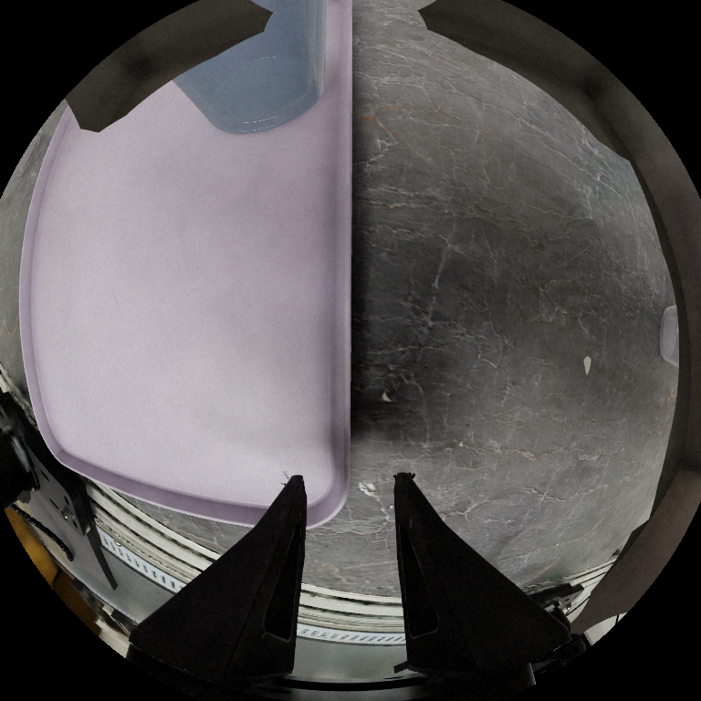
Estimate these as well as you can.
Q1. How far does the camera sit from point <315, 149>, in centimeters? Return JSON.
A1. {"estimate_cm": 9.5}

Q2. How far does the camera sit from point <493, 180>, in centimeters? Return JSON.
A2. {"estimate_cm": 10.3}

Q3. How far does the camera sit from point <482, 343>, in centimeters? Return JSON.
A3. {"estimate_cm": 11.6}

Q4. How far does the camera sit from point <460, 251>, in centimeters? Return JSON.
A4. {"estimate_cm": 10.9}

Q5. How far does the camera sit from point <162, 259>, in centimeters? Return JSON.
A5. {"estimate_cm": 10.0}

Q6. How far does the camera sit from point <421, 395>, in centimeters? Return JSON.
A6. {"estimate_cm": 11.9}

